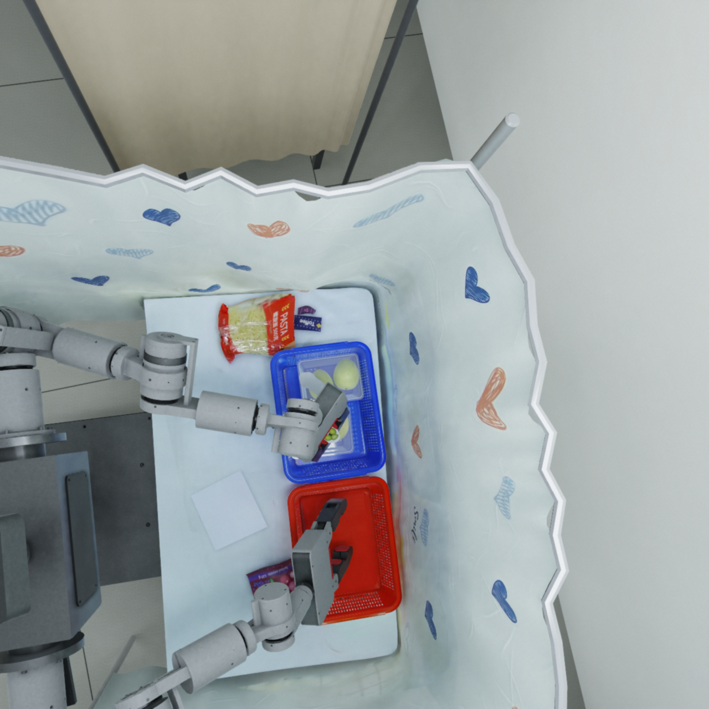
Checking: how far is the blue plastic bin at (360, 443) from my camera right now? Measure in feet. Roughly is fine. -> 6ft
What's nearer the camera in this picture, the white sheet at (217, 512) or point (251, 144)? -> the white sheet at (217, 512)
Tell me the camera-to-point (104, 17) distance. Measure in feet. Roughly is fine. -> 4ft
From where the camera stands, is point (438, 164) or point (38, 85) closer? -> point (438, 164)
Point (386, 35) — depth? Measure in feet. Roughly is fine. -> 9ft
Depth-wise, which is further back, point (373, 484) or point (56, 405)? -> point (56, 405)
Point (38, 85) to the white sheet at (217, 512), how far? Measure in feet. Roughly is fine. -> 6ft
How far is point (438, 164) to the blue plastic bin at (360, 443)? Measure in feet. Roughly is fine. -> 4ft
